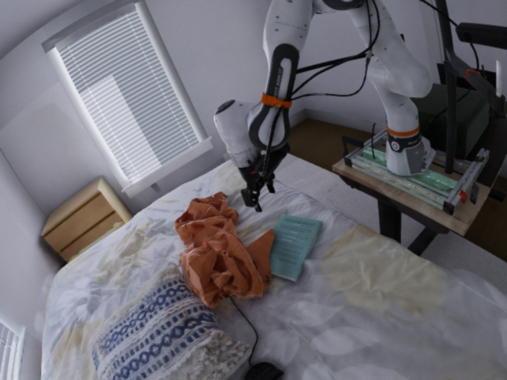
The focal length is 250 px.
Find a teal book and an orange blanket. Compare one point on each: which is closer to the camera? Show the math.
Teal book: pixel (300, 229), depth ≈ 85.0 cm
Orange blanket: pixel (236, 271), depth ≈ 67.5 cm
Depths: 67.5 < 85.0
Closer to the camera: orange blanket
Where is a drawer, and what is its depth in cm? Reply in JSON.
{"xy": [92, 217], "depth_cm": 202.4}
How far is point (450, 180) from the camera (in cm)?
66.5
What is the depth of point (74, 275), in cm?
114.8
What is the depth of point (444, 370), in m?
0.34
